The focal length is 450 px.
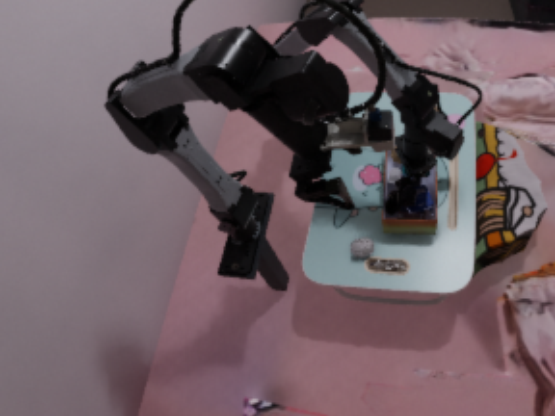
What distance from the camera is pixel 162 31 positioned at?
1.25 metres

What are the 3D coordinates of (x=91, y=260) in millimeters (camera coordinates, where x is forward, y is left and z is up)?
(1022, 453, -130)

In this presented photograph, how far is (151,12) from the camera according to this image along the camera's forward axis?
1.18m

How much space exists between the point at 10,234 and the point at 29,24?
17.02 inches

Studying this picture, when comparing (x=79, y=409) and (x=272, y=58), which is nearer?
(x=272, y=58)

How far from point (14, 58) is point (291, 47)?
1.984 ft

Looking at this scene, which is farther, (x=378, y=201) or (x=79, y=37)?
(x=378, y=201)

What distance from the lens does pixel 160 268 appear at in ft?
4.34

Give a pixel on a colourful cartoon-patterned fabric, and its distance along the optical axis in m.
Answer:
[507, 195], 0.952 m

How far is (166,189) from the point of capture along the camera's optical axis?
133.8cm

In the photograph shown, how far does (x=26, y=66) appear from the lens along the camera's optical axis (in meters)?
0.78

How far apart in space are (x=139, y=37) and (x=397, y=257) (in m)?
0.90

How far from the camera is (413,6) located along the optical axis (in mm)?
2463

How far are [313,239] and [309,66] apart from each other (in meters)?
0.67

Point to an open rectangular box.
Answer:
[409, 226]

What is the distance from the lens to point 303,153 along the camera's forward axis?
1.856 ft

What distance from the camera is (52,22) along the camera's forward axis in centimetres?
83.4

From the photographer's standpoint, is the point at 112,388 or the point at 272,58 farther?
the point at 112,388

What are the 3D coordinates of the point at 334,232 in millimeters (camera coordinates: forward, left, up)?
(1071, -137, -58)
